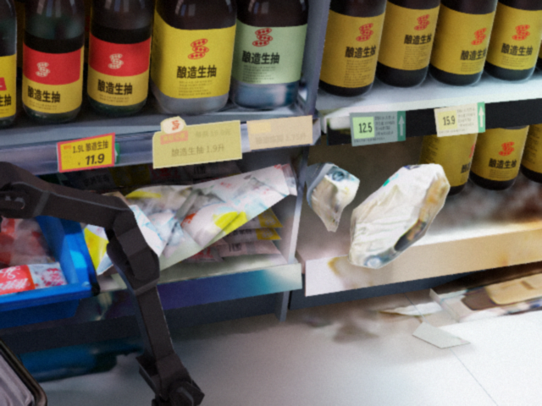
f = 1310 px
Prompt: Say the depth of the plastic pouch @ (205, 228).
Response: 2.29 m

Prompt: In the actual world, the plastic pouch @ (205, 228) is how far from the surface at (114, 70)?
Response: 0.33 m

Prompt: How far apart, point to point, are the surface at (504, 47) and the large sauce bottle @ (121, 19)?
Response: 0.76 m

